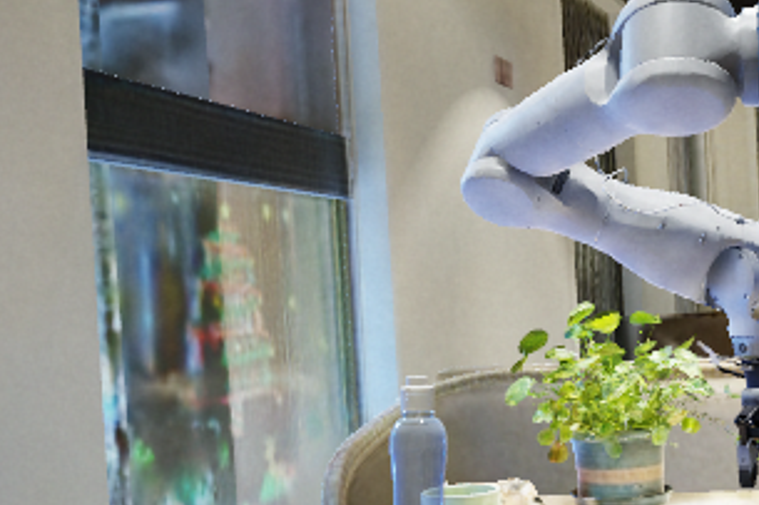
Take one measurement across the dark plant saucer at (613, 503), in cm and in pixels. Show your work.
Physical span ≈ 13.9 cm
Edge pixels: (575, 500), (668, 498)
Apparent span = sqrt((668 - 575)^2 + (500 - 498)^2) = 93 px
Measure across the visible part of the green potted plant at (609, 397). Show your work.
Physical span ≈ 23.6 cm
Edge pixels: (605, 341), (617, 499)
Apparent span = sqrt((617 - 605)^2 + (499 - 341)^2) = 158 px
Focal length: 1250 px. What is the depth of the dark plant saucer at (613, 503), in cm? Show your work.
Depth = focal length * physical span / apparent span = 1250 * 13.9 / 93 = 186.8 cm
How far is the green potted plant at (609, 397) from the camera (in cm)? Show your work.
Depth = focal length * physical span / apparent span = 1250 * 23.6 / 158 = 186.7 cm
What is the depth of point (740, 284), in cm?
144.2
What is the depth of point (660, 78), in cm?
117.4
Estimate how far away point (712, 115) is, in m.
1.217
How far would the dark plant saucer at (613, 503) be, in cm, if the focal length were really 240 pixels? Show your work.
Depth = focal length * physical span / apparent span = 240 * 13.9 / 93 = 35.9 cm
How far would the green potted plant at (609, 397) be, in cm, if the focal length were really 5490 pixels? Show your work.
Depth = focal length * physical span / apparent span = 5490 * 23.6 / 158 = 820.0 cm
